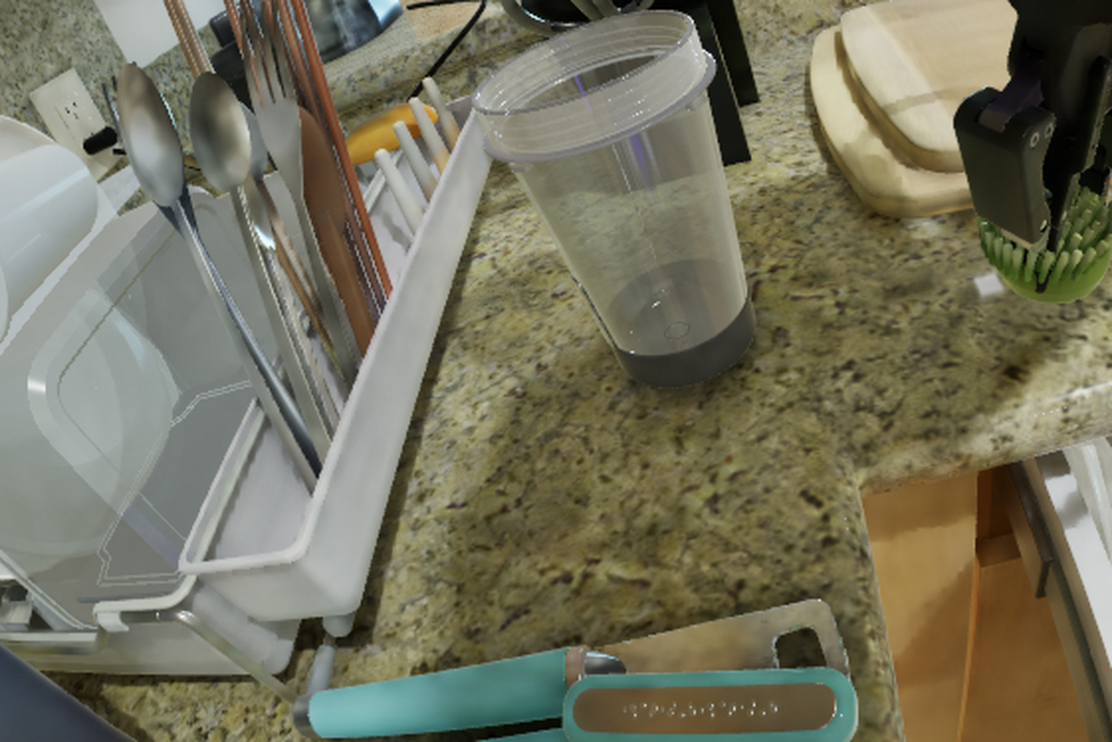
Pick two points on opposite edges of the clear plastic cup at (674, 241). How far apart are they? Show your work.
Real size ~ 17.6 cm
Edges: (560, 34), (738, 358)
Apparent size = sqrt((738 - 560)**2 + (358 - 34)**2) = 370 px
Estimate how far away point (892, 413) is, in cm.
31.4
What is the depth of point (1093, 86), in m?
0.216
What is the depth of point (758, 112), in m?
0.581
